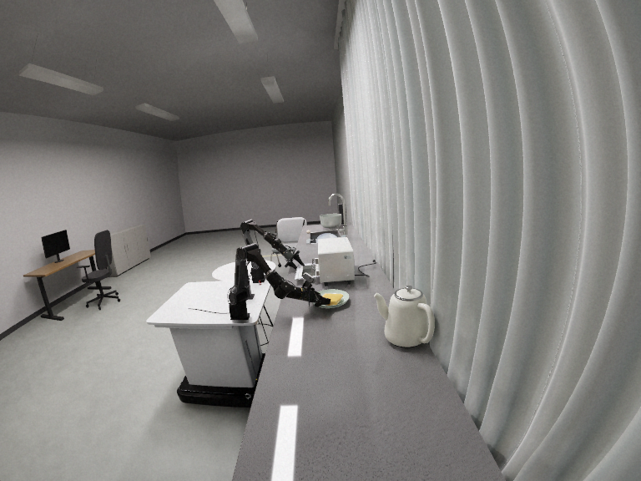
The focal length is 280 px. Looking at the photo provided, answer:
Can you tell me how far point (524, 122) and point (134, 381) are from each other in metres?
2.797

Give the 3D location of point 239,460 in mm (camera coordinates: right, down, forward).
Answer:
(-196, 530, 503)

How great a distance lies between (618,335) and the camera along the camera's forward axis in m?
0.179

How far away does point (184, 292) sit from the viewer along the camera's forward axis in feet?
6.038

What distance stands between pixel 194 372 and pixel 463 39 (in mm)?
2178

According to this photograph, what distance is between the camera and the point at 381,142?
1.488m

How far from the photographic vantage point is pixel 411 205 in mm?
1107

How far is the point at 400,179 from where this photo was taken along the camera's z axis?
3.990ft

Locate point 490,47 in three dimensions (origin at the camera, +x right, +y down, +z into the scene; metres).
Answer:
(0.344, -0.391, 0.392)

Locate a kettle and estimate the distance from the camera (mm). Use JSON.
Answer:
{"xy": [409, 316], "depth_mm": 901}

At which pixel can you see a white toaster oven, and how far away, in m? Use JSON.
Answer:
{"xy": [336, 262], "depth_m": 1.548}

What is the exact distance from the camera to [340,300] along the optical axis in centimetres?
138.4

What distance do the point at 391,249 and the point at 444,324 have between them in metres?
0.709

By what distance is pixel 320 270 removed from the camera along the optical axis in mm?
1559

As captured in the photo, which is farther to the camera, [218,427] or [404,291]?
[218,427]

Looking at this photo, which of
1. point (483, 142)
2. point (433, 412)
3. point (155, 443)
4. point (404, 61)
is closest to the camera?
point (483, 142)

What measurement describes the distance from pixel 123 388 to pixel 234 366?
3.841 ft

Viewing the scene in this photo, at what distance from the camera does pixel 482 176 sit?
1.855 feet

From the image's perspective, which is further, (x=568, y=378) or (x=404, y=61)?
(x=404, y=61)
